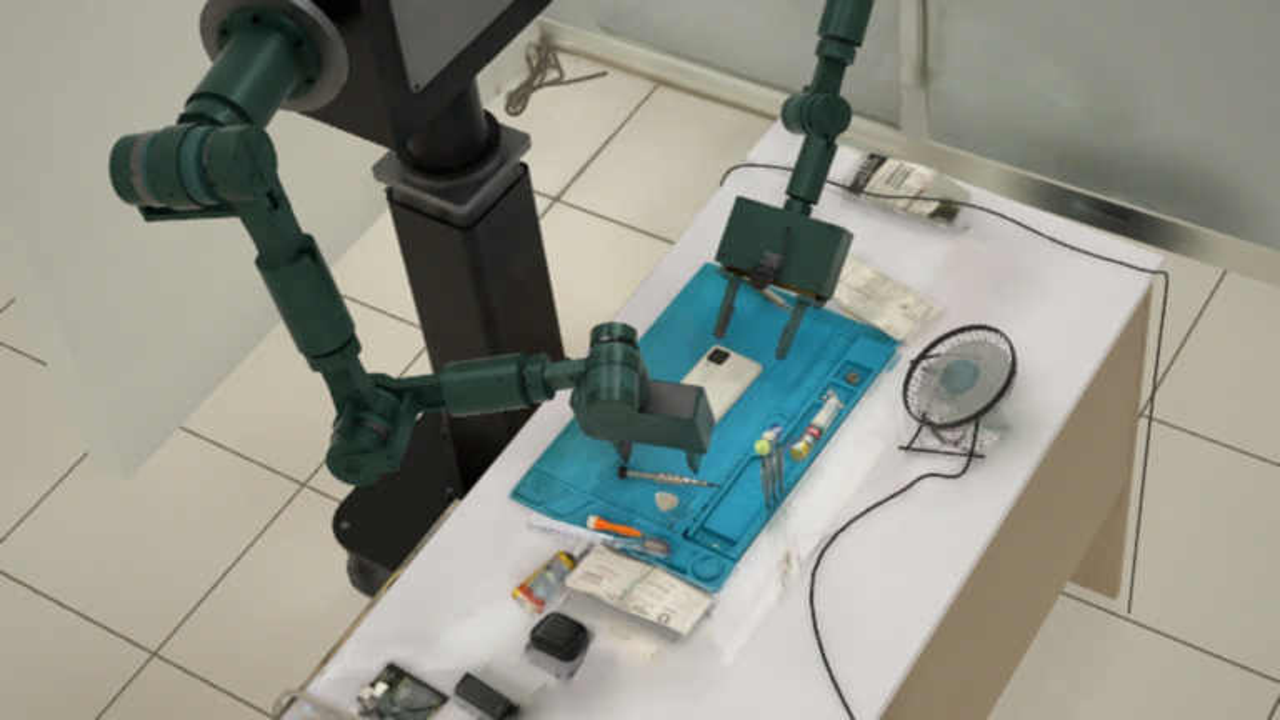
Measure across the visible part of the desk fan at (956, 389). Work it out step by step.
True span ≈ 13.6 cm
Opposite edges: (903, 384), (1009, 394)
Span in the image = sqrt((1009 - 903)^2 + (394 - 384)^2) = 106 px
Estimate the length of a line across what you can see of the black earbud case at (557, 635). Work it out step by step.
True span ≈ 6.1 cm
Opposite edges: (536, 625), (583, 648)
Span in the image = sqrt((583 - 536)^2 + (648 - 625)^2) = 52 px
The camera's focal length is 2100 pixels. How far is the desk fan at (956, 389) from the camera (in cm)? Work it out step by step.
Distance = focal length * true span / span in the image = 2100 * 13.6 / 106 = 269.4 cm
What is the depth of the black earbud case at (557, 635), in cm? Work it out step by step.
Distance = focal length * true span / span in the image = 2100 * 6.1 / 52 = 246.3 cm
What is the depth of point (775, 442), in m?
2.450
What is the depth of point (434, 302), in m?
2.761
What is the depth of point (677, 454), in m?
2.615
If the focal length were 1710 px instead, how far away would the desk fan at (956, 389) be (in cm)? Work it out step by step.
Distance = focal length * true span / span in the image = 1710 * 13.6 / 106 = 219.4 cm
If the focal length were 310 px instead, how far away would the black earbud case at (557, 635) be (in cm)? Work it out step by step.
Distance = focal length * true span / span in the image = 310 * 6.1 / 52 = 36.4 cm
